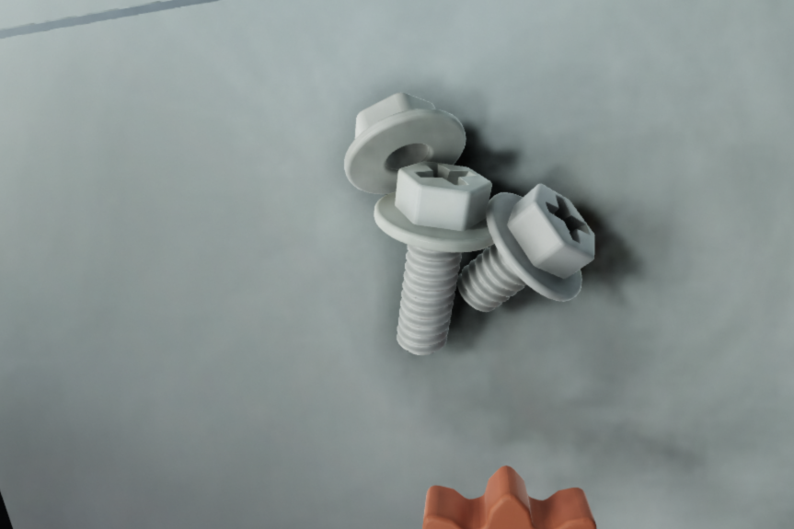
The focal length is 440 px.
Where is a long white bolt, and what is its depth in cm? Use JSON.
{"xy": [440, 229], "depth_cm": 10.4}
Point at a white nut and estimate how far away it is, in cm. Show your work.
Position in the image: (409, 120)
Edges: (344, 166), (453, 115)
Size in pixels = √((453 - 344)² + (166 - 115)²) = 120 px
Physical size ≈ 3.0 cm
Distance = focal length × physical size / size in pixels = 440 × 3.0 / 120 = 11.0 cm
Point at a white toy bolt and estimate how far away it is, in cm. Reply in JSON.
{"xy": [551, 258], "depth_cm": 10.5}
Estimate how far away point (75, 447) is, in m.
0.147
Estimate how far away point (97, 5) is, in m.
0.125
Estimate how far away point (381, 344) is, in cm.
13.9
